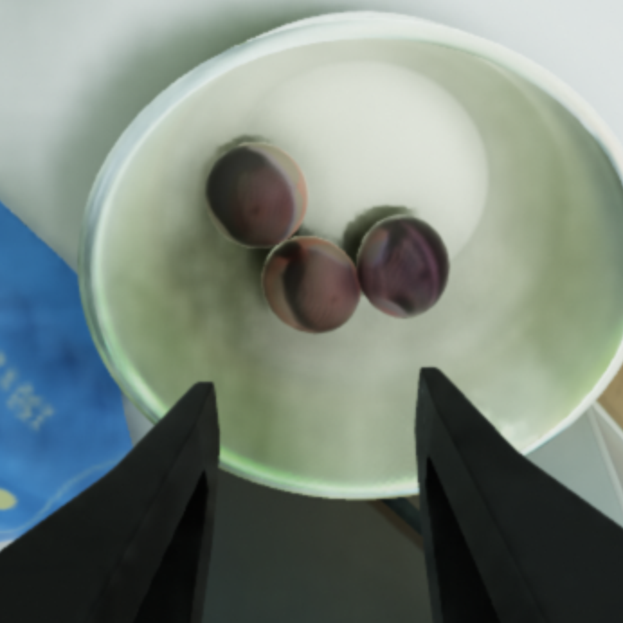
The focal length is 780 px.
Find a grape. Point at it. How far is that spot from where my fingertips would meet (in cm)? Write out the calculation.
Where the fingertips would meet: at (316, 402), depth ≈ 13.1 cm
Grape: at (395, 270), depth ≈ 19.5 cm
Ahead = object depth - fingertip depth = 19.5 - 13.1 = 6.4 cm
Right of the fingertips ≈ 1.9 cm
Down from the fingertips ≈ -2.6 cm
Distance = sqrt(ahead^2 + right^2 + down^2) = sqrt(6.4^2 + 1.9^2 + (-2.6)^2) = 7.2 cm
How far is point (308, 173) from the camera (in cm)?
20.5
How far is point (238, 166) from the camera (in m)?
0.18
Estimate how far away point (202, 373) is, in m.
0.20
